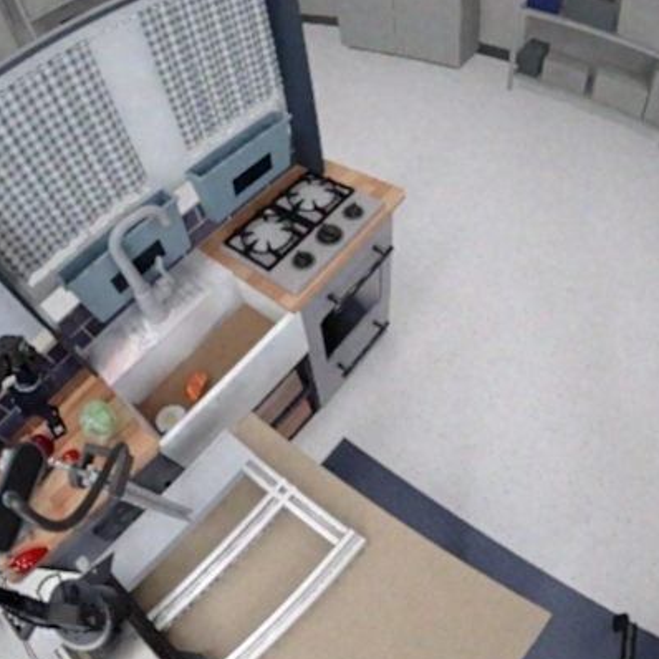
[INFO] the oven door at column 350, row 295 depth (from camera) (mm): 805
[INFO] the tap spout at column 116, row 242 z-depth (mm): 580
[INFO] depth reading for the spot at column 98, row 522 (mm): 598
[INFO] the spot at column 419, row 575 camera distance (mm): 500
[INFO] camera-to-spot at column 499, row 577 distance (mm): 891
